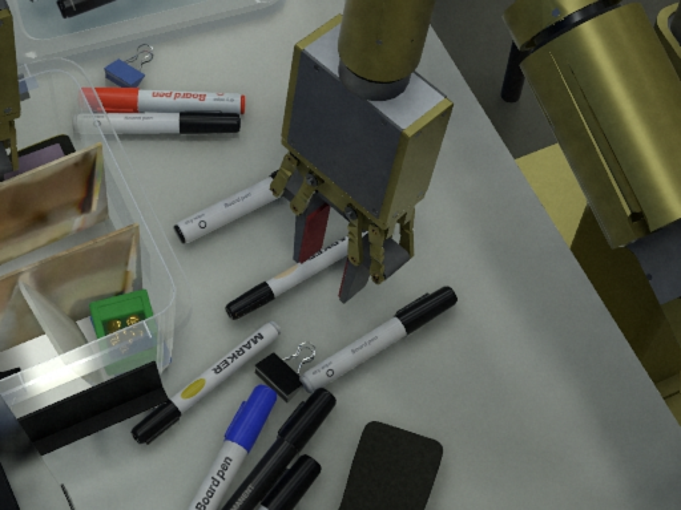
| dist the black binder clip seen at (x=282, y=384) to the black marker seen at (x=253, y=496) | 87 mm. |
| range to the black marker seen at (x=253, y=496) | 946 mm. |
| depth of the black binder clip seen at (x=282, y=384) | 990 mm. |
| the point at (x=140, y=379) vs the point at (x=424, y=55) farther | The point at (x=424, y=55). |
